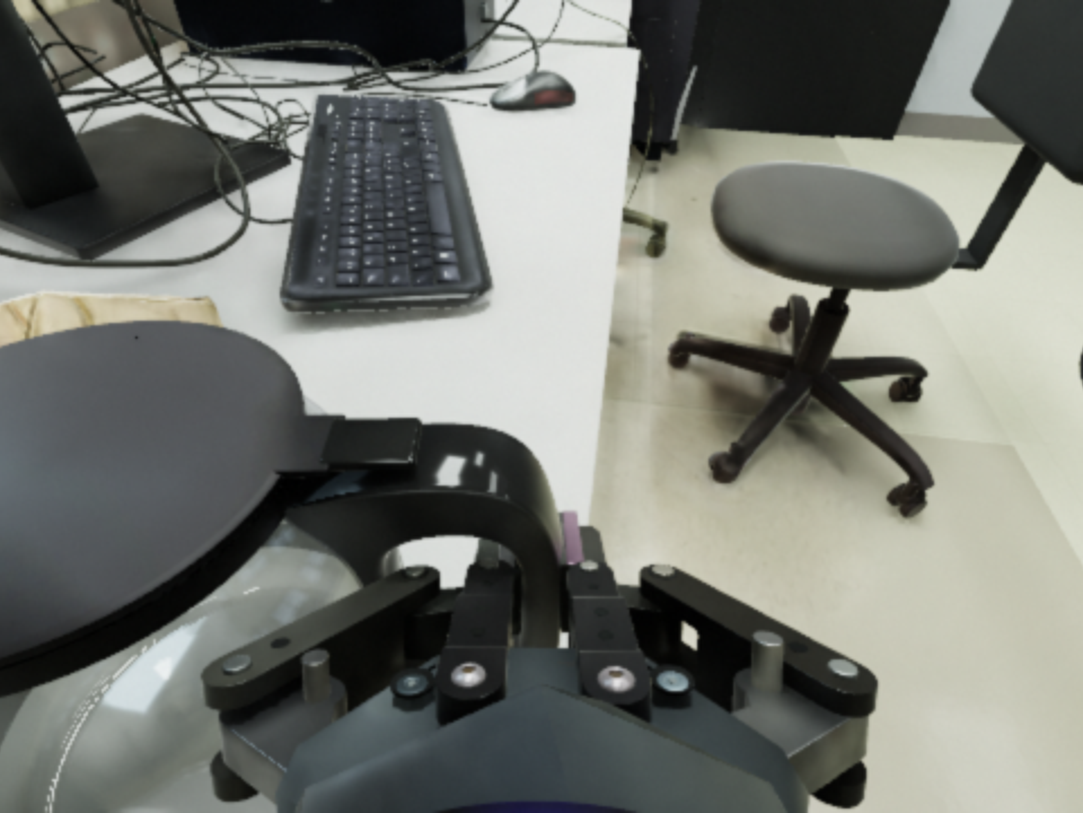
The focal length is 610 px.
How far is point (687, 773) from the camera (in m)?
0.070
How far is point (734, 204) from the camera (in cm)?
112.6
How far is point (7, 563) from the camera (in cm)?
12.1
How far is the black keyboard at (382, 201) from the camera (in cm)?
55.5
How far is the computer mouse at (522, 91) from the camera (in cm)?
80.6
